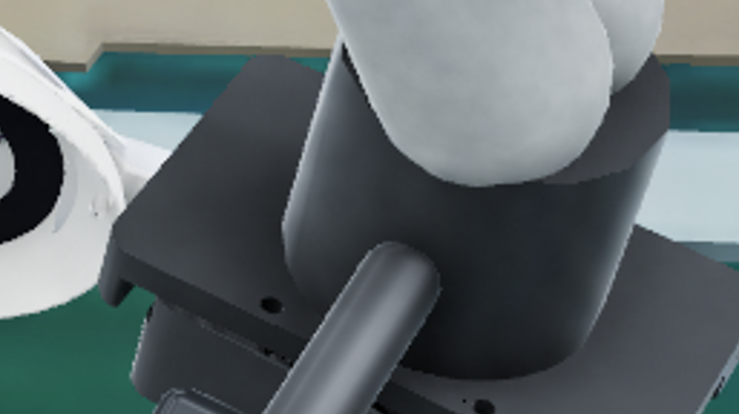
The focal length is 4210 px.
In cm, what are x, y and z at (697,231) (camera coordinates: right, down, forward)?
(7.3, 0.5, 93.3)

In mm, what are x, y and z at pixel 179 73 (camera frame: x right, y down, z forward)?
(-44, -31, 976)

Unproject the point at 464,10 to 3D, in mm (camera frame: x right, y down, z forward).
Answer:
(15, -31, 653)

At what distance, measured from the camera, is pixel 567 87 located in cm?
66.8

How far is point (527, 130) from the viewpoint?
668 mm

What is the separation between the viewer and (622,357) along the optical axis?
719mm

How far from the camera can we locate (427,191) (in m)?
0.68

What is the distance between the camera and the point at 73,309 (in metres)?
0.92

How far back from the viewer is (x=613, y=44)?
2.256 feet

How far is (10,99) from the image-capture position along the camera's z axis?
813 millimetres

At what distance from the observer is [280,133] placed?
2.437 feet

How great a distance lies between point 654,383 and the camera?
0.72 meters
